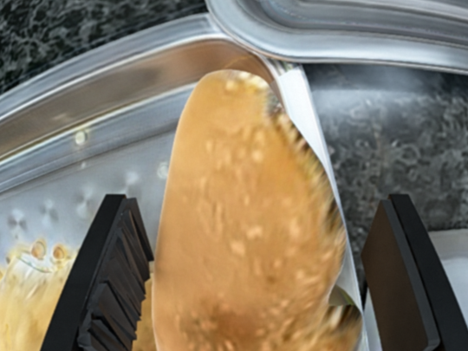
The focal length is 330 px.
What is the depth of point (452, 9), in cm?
13.5
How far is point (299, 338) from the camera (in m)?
0.093
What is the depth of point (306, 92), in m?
0.122
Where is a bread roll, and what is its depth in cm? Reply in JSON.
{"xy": [214, 258], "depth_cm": 9.2}
